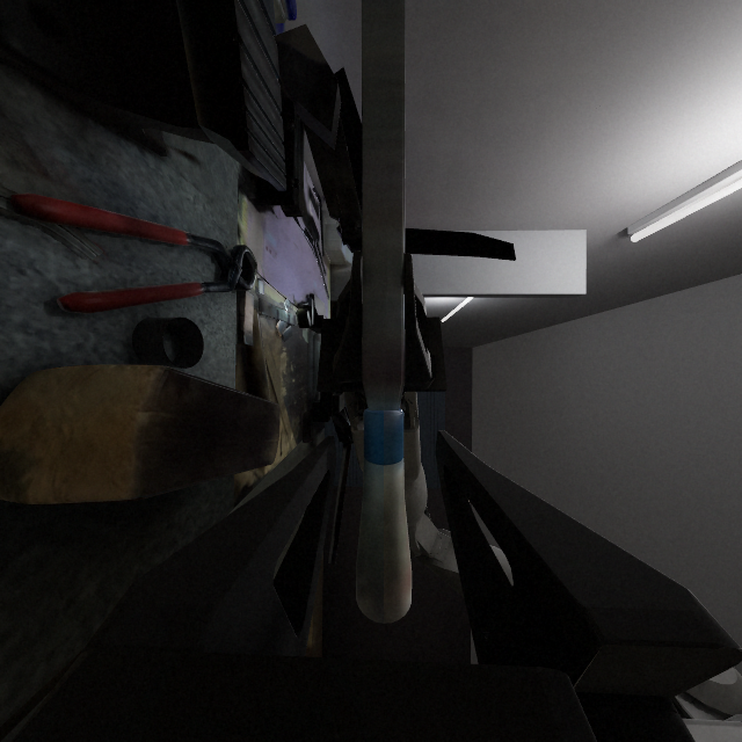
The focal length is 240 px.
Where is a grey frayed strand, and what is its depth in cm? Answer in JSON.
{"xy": [86, 245], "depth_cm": 14.8}
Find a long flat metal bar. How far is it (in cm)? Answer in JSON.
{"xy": [384, 262], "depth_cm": 11.1}
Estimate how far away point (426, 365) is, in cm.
14.8
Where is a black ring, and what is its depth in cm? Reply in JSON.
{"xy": [143, 333], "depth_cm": 18.1}
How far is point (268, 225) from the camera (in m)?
0.44
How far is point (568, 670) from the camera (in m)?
0.04
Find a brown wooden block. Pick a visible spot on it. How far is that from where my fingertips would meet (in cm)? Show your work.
Where the fingertips would meet: at (385, 444), depth ≈ 11.3 cm
Brown wooden block: at (148, 433), depth ≈ 11.5 cm
Forward = object depth - fingertip depth = 11.5 - 11.3 = 0.2 cm
Right of the fingertips ≈ -11.3 cm
Down from the fingertips ≈ -0.4 cm
Distance = √(forward² + right² + down²) = √(0.2² + (-11.3)² + (-0.4)²) = 11.3 cm
